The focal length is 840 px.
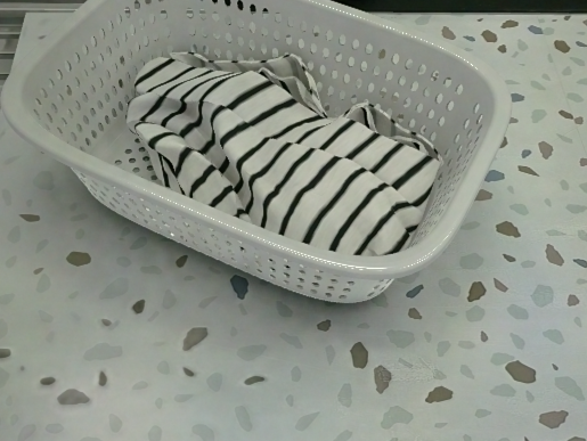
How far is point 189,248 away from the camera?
641mm

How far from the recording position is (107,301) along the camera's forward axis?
1.999ft

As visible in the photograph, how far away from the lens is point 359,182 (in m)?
0.598

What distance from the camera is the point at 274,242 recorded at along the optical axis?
1.692 ft

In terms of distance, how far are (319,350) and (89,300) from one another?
0.559ft

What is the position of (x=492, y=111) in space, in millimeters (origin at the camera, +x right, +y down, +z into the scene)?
(144, -79, 600)

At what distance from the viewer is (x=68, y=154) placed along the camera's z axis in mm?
557

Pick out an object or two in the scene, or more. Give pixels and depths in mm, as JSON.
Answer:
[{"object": "white plastic laundry basket", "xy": [353, 279], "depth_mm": 554}]

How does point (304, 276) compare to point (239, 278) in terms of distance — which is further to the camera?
point (239, 278)

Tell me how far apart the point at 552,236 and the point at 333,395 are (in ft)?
0.745

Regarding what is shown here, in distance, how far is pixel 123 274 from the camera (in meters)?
0.625

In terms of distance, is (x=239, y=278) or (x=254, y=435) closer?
(x=254, y=435)

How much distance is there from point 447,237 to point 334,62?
22.7 centimetres

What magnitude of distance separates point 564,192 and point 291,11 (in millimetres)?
271

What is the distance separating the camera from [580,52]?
80.5 cm

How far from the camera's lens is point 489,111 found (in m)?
0.607

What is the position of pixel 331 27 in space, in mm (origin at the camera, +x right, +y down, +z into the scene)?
(30, -156, 674)

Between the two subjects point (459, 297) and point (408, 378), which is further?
point (459, 297)
